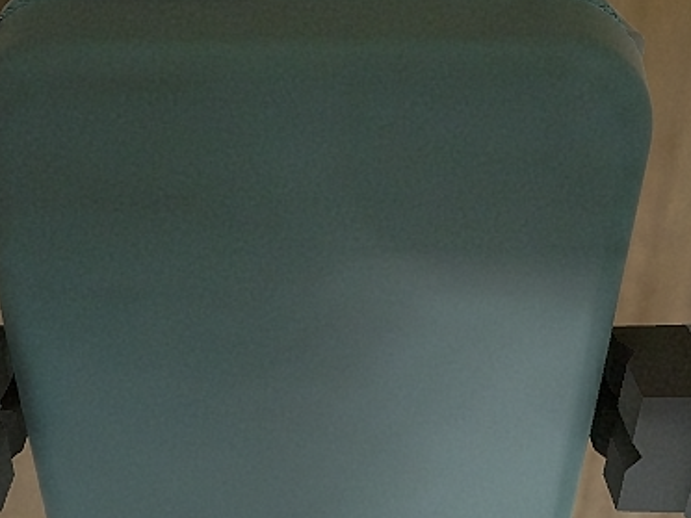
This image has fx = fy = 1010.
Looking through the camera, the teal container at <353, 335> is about 0.12 metres away.
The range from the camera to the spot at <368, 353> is 0.12 metres.
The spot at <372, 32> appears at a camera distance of 0.10 metres.
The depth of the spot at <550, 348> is 0.12 metres.
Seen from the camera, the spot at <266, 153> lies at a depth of 0.11 metres.
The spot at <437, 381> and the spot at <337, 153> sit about 0.03 metres from each other.
